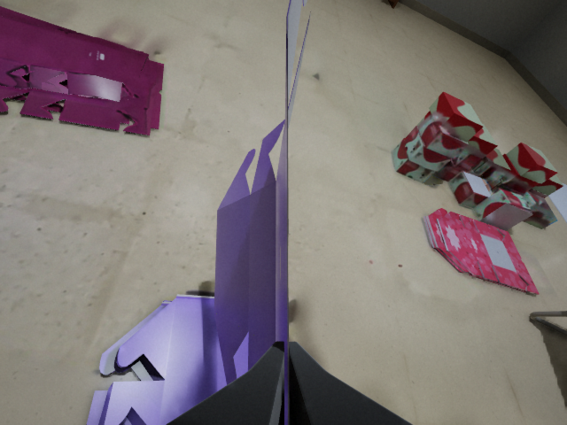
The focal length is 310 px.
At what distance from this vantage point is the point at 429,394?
0.697m

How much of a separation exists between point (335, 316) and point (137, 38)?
1132 millimetres

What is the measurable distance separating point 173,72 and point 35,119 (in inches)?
18.02

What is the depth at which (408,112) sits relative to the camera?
160.1cm

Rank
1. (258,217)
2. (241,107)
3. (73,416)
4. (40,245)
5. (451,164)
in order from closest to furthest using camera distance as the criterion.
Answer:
(258,217), (73,416), (40,245), (241,107), (451,164)

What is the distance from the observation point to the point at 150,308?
1.914ft

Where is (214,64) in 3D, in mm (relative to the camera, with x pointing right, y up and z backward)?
(-263, 569, -1173)

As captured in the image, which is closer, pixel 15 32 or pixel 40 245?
pixel 40 245

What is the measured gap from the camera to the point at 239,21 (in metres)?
1.478

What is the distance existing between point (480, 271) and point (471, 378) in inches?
14.98

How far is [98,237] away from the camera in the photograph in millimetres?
625

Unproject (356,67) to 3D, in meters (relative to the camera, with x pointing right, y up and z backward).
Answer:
(0.406, 0.804, -1.697)

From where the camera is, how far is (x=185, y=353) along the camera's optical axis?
1.751ft

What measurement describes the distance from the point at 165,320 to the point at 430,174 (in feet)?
3.500

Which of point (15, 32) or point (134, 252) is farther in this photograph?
point (15, 32)

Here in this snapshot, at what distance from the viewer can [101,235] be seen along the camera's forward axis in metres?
0.630

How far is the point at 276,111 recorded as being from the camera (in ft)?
3.753
